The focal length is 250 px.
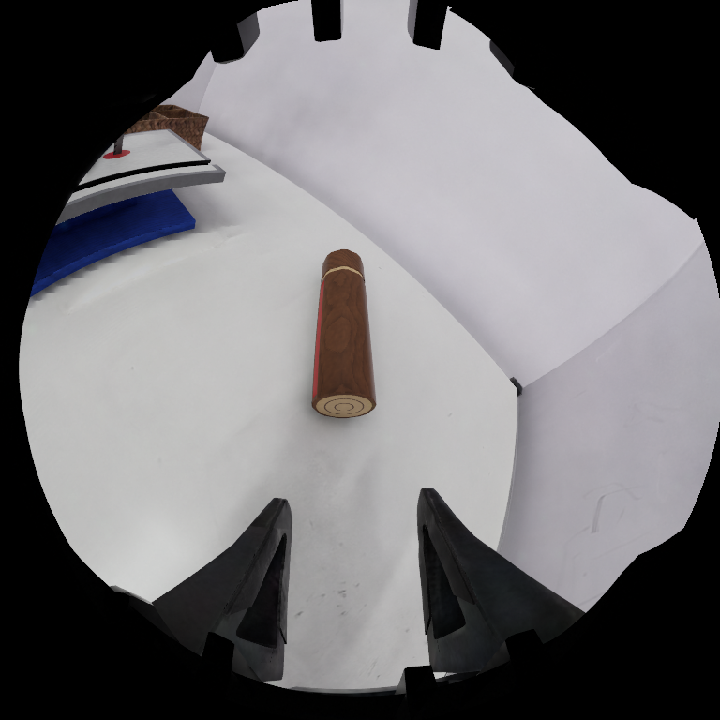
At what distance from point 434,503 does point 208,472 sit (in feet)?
0.42

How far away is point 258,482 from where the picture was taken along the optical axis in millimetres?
137

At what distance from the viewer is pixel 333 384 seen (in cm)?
15.9

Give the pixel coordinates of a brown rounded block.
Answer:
[340, 259]

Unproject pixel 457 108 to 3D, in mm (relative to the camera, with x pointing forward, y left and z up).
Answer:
(225, -148, 385)

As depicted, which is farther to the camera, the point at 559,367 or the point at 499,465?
the point at 559,367

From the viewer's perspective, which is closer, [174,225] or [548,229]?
[174,225]

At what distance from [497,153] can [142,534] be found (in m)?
0.55

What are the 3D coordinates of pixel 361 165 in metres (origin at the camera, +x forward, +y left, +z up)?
(0.351, -0.002, 0.343)

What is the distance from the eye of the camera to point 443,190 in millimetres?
322

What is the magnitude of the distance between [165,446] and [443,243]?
17.39 inches

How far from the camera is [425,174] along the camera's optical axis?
1.046 ft

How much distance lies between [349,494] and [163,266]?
0.25 metres

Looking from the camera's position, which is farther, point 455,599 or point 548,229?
point 548,229

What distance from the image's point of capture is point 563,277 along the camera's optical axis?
11.68 inches

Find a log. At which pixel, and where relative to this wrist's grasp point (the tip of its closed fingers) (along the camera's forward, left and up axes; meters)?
(347,359), offset (0.081, 0.003, 0.060)

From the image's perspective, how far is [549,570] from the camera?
0.466 feet

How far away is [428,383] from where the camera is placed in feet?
0.89

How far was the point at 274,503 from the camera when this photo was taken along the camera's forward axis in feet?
0.26
